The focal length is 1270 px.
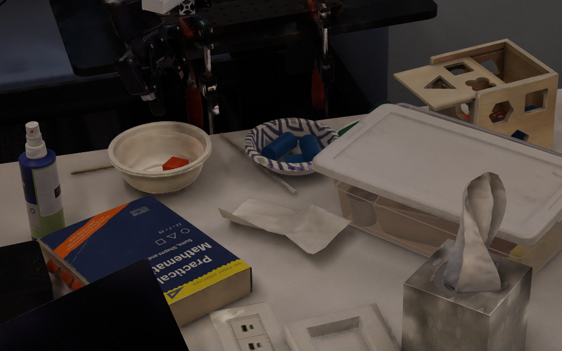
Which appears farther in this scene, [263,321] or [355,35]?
[355,35]

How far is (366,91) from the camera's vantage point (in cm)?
349.5

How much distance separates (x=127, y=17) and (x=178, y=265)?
370 millimetres

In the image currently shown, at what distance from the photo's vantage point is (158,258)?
168.3 cm

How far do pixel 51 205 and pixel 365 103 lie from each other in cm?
184.9

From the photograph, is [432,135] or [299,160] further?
[299,160]

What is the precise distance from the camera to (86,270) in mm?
1662

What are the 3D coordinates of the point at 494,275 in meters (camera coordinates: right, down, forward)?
(0.242, 0.113, 1.441)

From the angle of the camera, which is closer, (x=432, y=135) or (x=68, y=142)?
(x=432, y=135)

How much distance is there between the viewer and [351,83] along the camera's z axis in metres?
3.610

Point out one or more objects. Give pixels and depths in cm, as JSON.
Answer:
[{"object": "white bowl", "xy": [189, 144], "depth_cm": 195.6}, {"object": "white paper napkin", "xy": [325, 227], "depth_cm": 177.2}, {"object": "spray bottle", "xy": [41, 183], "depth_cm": 172.9}, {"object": "blue cylinder", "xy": [275, 148], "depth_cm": 193.9}]

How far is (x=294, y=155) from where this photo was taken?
193.6cm

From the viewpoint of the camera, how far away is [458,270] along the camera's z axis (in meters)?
1.462

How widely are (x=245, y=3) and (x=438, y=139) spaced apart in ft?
1.604

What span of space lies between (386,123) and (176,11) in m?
0.464

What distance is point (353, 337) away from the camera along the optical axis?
1.581 m

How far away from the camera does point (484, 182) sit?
4.744 ft

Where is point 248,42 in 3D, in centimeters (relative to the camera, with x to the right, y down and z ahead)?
(-5.2, -20.9, 200.8)
